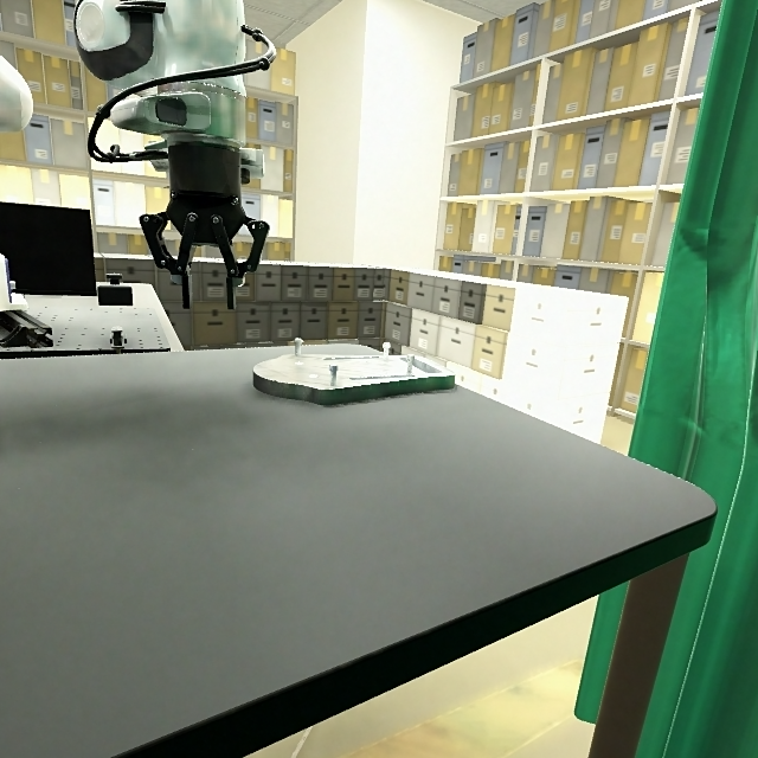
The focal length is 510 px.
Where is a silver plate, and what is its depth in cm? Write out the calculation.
Pixel: (353, 379)
Edges: (253, 369), (454, 377)
Span in pixels = √((454 − 253)² + (377 − 369)²) = 201 px
Real span ≈ 27.5 cm
Distance = focal length × real span ÷ span in pixels = 510 × 27.5 ÷ 201 = 69.8 cm
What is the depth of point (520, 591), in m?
0.303
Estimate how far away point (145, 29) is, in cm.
48.8
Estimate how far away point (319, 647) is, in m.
0.251
